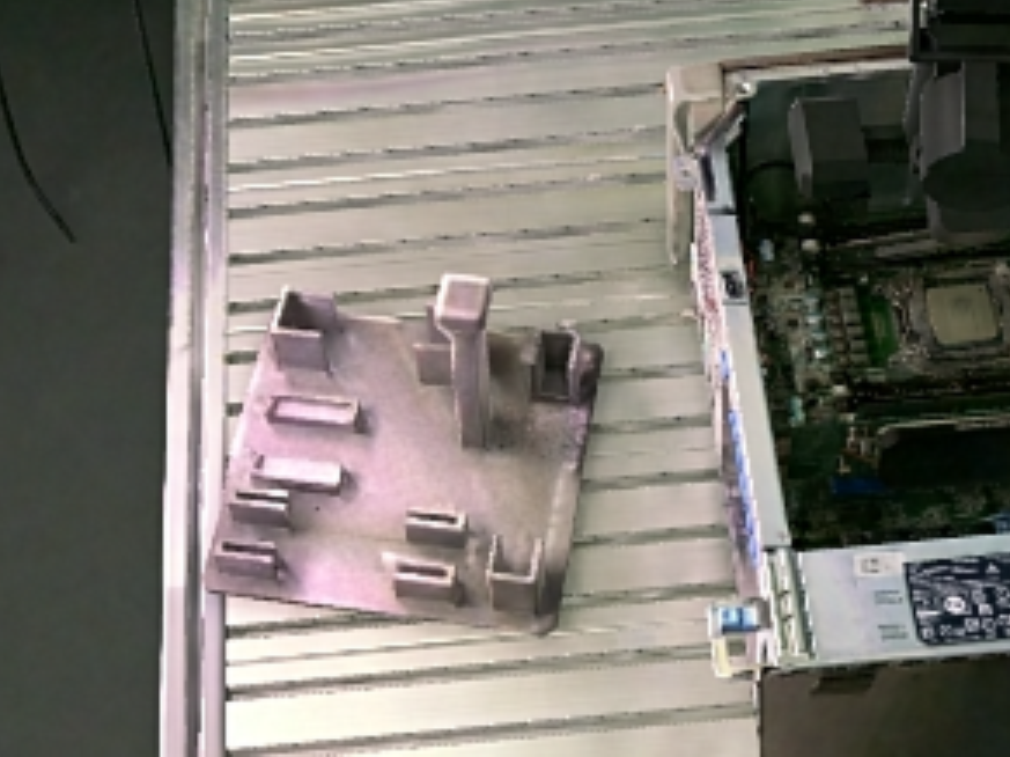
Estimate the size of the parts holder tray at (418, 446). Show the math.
Actual size ~ 21.9 cm
Opposite edges: (239, 416), (582, 475)
Size in pixels = sqrt((582 - 239)**2 + (475 - 416)**2) = 348 px
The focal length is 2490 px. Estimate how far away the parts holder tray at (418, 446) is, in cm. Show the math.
Depth = focal length * actual size / size in pixels = 2490 * 21.9 / 348 = 156.7 cm
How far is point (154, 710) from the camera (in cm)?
232.0
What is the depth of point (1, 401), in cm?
255.3
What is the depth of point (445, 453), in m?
1.536
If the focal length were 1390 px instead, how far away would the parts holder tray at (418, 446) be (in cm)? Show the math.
Depth = focal length * actual size / size in pixels = 1390 * 21.9 / 348 = 87.5 cm
